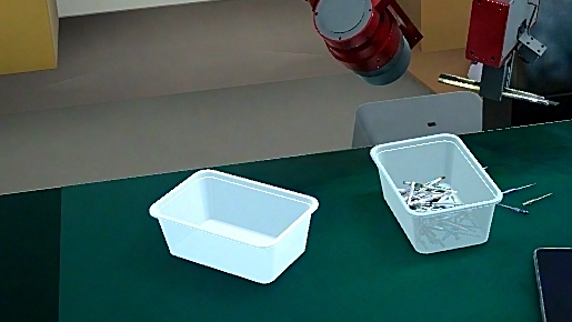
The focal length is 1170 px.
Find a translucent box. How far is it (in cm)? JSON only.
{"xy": [432, 229], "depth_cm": 132.8}
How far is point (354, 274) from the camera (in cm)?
131.6
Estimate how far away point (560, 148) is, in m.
1.568
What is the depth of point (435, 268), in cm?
132.2
